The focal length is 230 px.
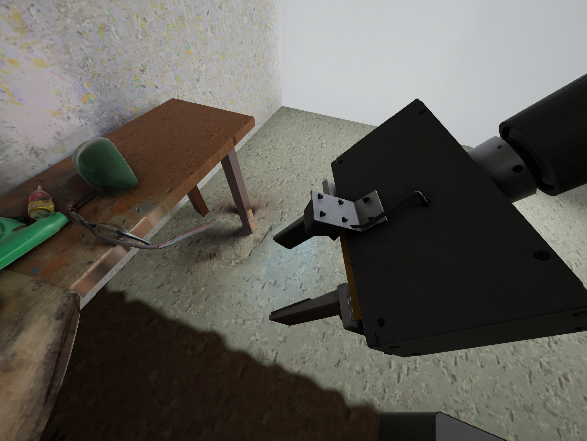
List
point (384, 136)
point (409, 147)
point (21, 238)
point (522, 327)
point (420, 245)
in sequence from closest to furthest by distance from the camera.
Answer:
point (522, 327), point (420, 245), point (409, 147), point (384, 136), point (21, 238)

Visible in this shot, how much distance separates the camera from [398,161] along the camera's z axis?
0.156 meters

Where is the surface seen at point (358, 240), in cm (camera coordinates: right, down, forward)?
(4.3, 1.3, 14.8)

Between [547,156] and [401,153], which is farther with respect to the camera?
[401,153]

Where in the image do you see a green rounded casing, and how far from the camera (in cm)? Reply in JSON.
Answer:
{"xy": [92, 153], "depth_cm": 48.0}

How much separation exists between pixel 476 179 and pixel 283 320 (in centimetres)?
16.3

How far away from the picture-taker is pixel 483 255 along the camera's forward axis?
97mm

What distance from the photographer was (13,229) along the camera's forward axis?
0.402 m

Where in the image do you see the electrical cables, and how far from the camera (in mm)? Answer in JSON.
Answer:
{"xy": [98, 236], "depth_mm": 407}

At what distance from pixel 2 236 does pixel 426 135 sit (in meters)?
0.636

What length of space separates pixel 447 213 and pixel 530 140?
4.7 centimetres

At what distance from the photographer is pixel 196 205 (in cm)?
102.2

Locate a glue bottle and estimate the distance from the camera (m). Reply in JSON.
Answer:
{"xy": [38, 212], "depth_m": 0.430}

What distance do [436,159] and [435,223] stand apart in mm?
43

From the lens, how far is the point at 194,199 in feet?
3.200

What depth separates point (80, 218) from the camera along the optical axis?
0.419 m

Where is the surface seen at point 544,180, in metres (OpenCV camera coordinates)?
(0.136, -0.022, 0.122)

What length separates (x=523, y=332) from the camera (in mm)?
95

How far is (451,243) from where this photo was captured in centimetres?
10.8

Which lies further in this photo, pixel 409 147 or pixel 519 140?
pixel 409 147
